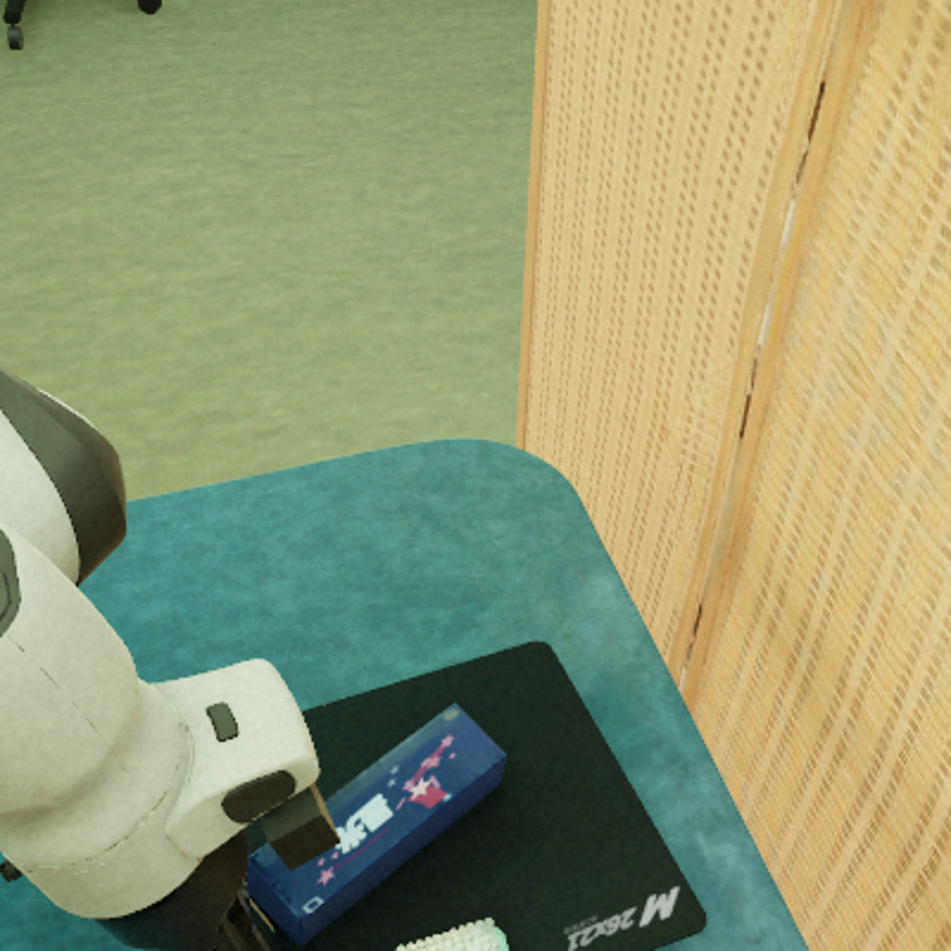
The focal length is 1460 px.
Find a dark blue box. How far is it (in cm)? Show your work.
Position in the image: (374, 802)
Opposite edges: (265, 910), (482, 732)
Apparent span = √((482 - 265)² + (910 - 732)²) = 281 px
Physical span ≈ 16.9 cm
Depth = focal length × physical span / apparent span = 1460 × 16.9 / 281 = 87.8 cm
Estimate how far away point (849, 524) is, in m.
0.97
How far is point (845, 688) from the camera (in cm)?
102.1
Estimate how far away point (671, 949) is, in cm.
83.5
